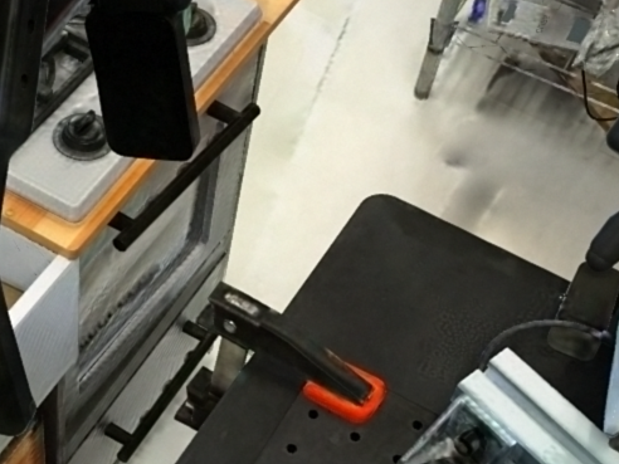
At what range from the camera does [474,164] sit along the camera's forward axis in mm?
1859

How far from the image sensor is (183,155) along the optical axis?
295mm

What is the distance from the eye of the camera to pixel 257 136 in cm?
183.0

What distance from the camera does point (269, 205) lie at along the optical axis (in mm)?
1749

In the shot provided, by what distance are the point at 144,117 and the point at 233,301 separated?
1.289ft

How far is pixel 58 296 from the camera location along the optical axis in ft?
3.088

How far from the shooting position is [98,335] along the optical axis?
1193 mm

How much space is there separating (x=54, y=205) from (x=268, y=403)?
32.0cm

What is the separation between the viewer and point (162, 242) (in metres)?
1.229

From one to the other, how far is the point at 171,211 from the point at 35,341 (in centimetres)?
29.6

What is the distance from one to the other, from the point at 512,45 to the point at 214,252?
85.7 cm

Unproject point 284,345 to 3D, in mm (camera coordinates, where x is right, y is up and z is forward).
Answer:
(-13, -61, 672)

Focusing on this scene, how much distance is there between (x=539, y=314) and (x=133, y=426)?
71.8 centimetres

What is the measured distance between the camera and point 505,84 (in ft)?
6.484

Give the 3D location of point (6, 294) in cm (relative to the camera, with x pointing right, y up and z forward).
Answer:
(-24.5, -5.1, 99.1)

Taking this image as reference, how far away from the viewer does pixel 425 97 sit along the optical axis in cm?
192.5

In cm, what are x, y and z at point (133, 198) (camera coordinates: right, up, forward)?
(-15.1, 2.9, 106.5)
